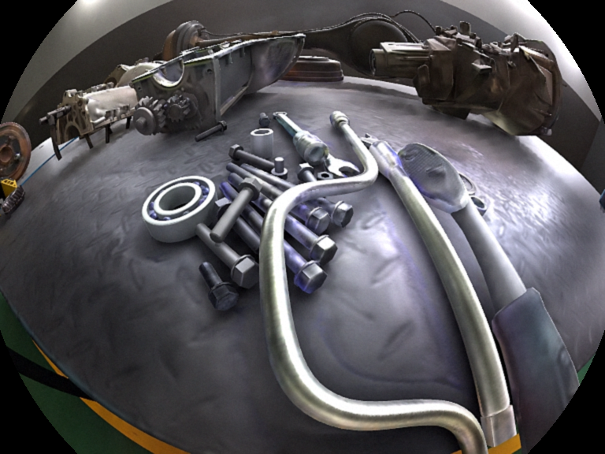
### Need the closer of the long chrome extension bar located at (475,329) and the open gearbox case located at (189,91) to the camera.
long chrome extension bar

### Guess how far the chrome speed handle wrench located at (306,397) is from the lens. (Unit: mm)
48

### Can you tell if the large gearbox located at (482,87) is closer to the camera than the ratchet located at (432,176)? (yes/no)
No.

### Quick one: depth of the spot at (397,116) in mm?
330

